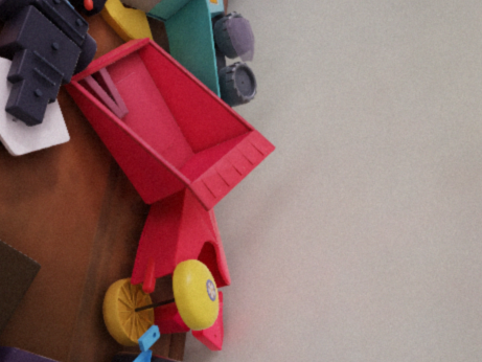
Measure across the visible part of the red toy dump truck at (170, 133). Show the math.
True span ≈ 18.6 cm
Edges: (99, 57), (227, 193)
Span in the image = sqrt((227 - 99)^2 + (193 - 57)^2) = 187 px
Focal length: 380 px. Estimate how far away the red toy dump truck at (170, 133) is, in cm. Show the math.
Depth = focal length * true span / span in the image = 380 * 18.6 / 187 = 37.8 cm
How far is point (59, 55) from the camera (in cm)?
31.5
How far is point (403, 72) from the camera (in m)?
0.523
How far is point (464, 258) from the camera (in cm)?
41.9
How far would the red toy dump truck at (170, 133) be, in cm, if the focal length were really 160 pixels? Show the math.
Depth = focal length * true span / span in the image = 160 * 18.6 / 187 = 15.9 cm
